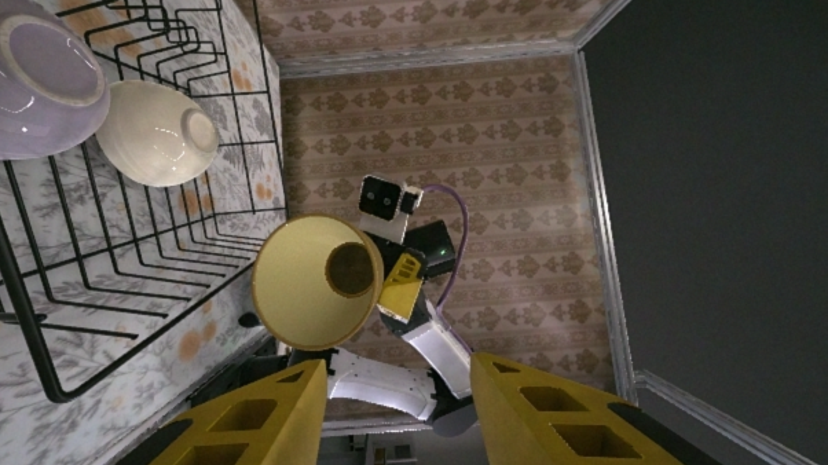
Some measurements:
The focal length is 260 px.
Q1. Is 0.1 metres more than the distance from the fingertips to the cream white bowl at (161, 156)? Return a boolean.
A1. false

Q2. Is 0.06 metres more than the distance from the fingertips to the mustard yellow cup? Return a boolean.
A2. false

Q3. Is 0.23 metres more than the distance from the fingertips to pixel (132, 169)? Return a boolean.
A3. false

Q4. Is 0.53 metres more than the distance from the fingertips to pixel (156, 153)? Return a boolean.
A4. true

